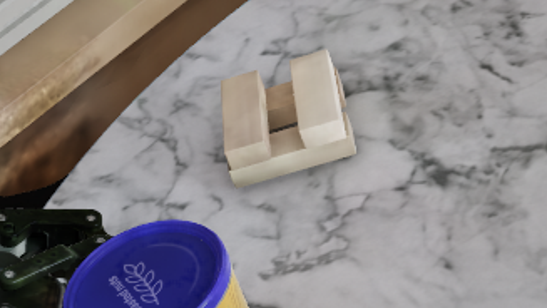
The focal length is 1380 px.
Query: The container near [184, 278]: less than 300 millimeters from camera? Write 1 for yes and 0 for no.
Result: 0
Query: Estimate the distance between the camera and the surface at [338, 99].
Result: Estimated at 832 millimeters.
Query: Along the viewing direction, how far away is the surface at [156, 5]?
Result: Maybe 1111 millimeters.
